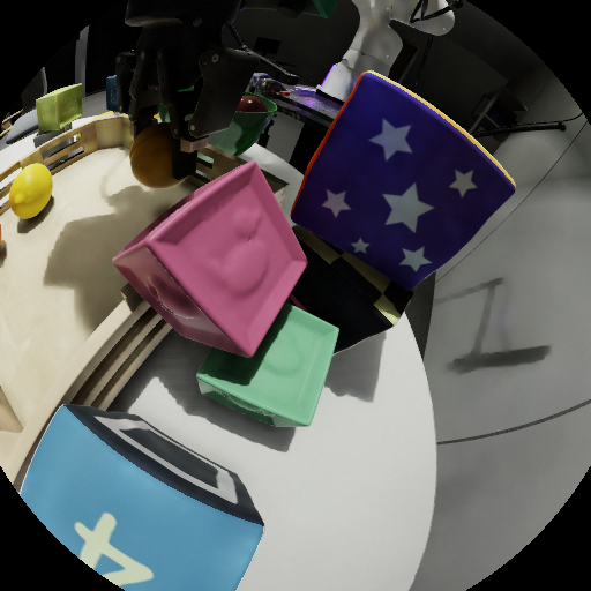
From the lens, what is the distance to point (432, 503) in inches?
4.89

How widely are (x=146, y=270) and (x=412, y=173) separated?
0.345 ft

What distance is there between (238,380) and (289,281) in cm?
4.9

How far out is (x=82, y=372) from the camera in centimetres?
6.7

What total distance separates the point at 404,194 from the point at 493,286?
4.069 ft

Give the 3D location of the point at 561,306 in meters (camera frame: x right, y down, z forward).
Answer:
(0.908, 0.037, 0.425)

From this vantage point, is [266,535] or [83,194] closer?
[266,535]

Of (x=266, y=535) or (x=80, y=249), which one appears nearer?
(x=266, y=535)

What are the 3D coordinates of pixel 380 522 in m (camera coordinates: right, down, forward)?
(0.064, 0.172, 0.110)

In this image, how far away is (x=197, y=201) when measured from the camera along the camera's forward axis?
0.06 meters

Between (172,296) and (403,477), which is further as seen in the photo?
(403,477)

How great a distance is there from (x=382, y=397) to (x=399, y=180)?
0.16m

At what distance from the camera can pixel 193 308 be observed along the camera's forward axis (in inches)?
2.97

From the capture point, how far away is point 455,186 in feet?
0.23

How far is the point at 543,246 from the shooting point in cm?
60.8

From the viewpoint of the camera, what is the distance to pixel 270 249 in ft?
0.30

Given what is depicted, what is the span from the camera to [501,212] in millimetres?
1057
